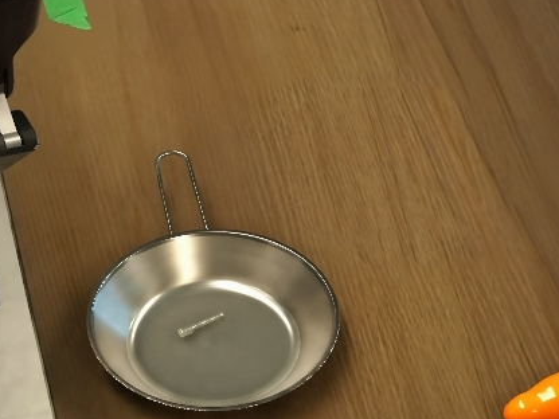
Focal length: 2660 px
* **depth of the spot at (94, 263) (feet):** 4.9
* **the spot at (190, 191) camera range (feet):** 5.1
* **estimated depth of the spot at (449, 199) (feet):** 5.1
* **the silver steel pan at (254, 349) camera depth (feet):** 4.8
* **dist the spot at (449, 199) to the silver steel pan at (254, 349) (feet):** 0.5
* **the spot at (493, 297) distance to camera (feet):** 4.9
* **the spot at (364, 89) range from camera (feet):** 5.3
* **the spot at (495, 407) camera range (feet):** 4.7
